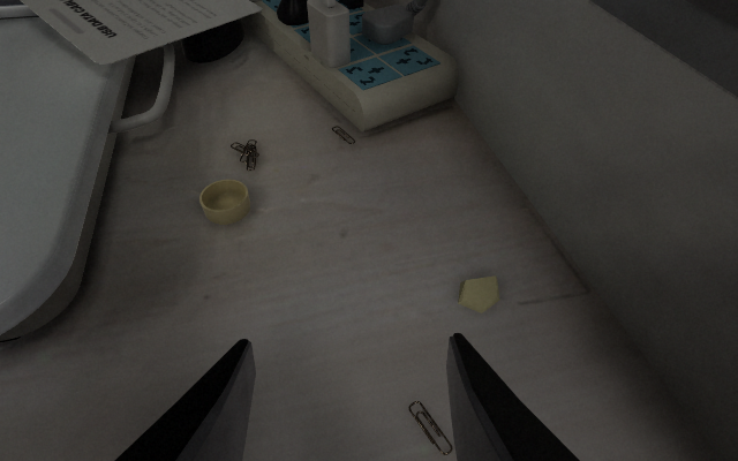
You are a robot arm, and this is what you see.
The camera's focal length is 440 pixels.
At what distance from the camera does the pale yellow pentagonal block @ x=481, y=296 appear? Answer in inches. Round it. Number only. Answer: 10
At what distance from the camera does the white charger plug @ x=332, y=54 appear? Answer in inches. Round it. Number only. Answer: 14
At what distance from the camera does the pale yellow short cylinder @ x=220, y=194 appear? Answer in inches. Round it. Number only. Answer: 12
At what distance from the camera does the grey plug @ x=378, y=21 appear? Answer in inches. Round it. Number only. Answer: 15
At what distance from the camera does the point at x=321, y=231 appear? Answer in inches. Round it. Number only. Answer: 11
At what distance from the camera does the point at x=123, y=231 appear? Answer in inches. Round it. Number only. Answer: 11
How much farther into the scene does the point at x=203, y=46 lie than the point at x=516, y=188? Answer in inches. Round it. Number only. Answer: 4
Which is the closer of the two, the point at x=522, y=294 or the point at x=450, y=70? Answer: point at x=522, y=294
